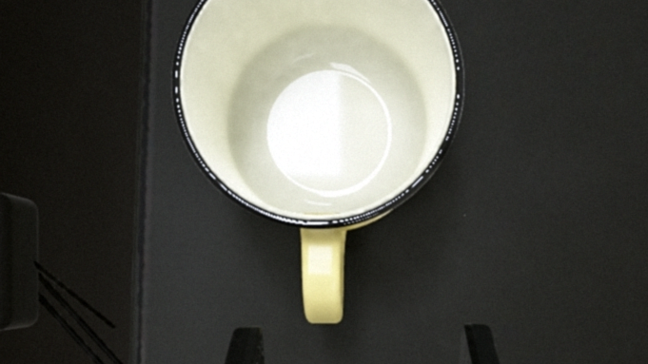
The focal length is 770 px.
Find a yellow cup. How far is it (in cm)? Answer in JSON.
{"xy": [318, 29], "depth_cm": 31.9}
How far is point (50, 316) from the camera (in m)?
0.607
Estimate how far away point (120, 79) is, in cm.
78.6
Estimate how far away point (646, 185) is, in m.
0.335
